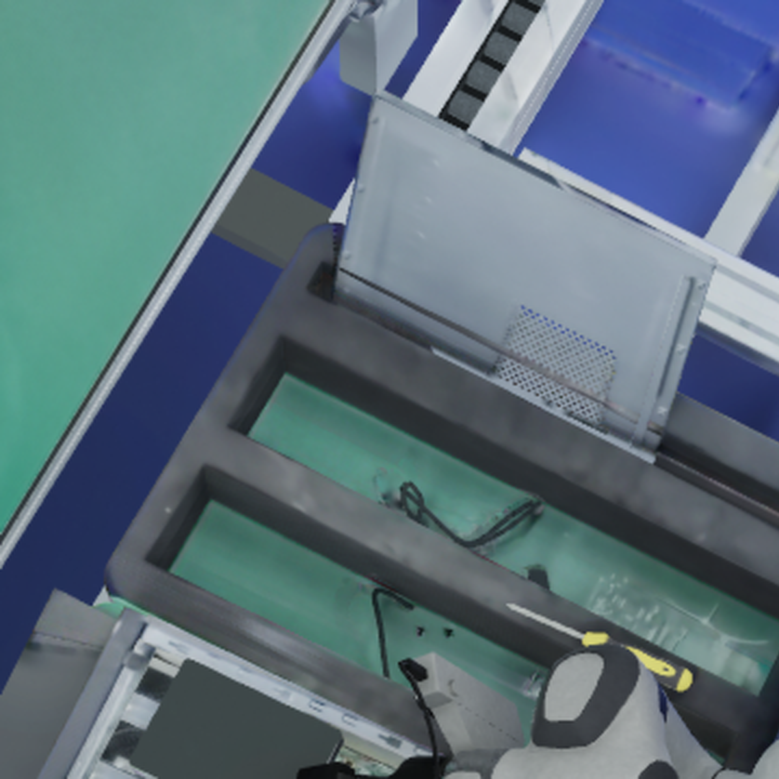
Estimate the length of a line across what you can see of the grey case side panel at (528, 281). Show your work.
True span ~ 33.2 cm
Opposite edges: (352, 193), (685, 361)
Span in pixels = sqrt((685 - 352)**2 + (361 - 193)**2) = 373 px
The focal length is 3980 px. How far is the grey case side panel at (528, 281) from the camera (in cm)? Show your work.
Depth = focal length * true span / span in pixels = 3980 * 33.2 / 373 = 354.3 cm
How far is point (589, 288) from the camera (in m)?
3.48
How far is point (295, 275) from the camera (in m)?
3.60
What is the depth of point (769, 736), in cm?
348.1
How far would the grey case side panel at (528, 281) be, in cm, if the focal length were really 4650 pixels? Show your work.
Depth = focal length * true span / span in pixels = 4650 * 33.2 / 373 = 413.9 cm
